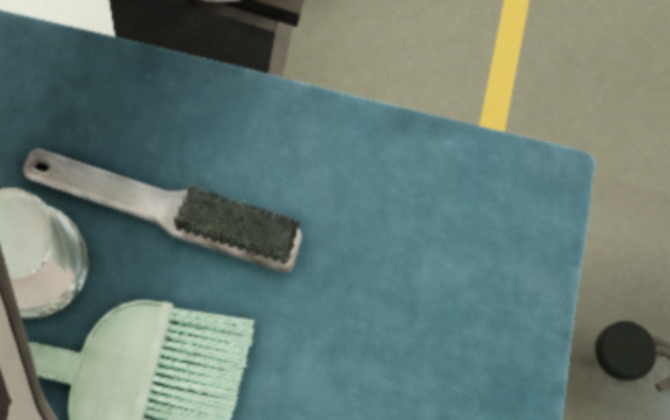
> Quick one: depth of the grey brush near (282, 239) in millimetres?
The depth is 666 mm.
> distance from the grey brush near (282, 239) to the surface at (356, 392) in millimetres?
Straight line: 123 mm.
> How far into the scene is the surface at (394, 111), counting from the camera in millimetres?
746 mm or so.
> From this vantage point, how far off is the surface at (333, 378) in millimetres?
Roughly 673 mm.
